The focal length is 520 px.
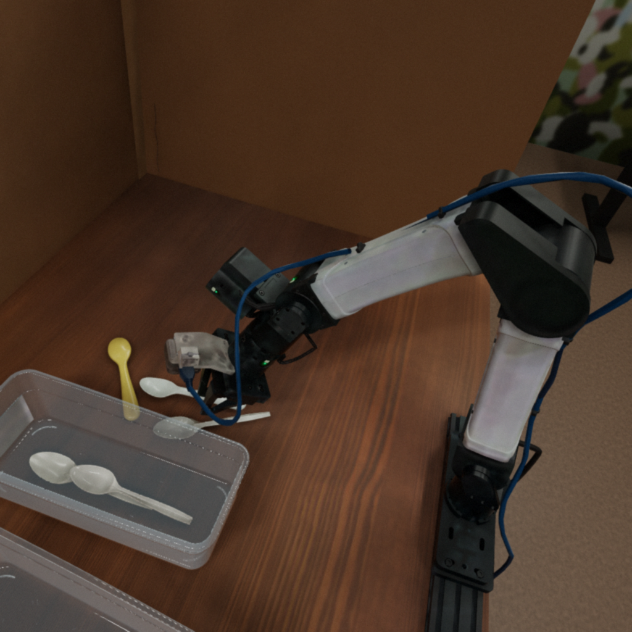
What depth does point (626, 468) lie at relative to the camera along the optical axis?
5.602 ft

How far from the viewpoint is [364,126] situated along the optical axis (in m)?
0.956

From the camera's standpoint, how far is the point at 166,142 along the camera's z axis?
3.589 feet

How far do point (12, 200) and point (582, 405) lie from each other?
185.5cm

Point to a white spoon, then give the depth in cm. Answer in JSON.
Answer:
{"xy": [106, 481], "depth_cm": 65.1}

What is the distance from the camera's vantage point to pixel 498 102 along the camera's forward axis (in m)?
0.871

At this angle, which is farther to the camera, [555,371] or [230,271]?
[230,271]

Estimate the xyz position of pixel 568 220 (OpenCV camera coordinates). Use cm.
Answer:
(21.5, -8.1, 44.2)

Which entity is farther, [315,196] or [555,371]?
[315,196]

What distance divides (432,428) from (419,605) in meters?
0.257

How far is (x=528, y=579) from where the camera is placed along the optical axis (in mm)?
1405

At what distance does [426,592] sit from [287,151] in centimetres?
79.8

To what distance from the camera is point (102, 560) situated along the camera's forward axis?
0.602 m

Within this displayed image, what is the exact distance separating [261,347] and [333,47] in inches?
22.01

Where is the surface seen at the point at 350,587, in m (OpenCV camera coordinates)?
(0.042, 0.327, 0.623)

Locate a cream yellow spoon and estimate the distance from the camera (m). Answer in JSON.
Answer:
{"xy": [115, 350], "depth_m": 0.794}

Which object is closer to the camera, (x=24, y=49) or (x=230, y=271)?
(x=230, y=271)

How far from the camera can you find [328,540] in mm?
657

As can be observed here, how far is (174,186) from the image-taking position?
1.142m
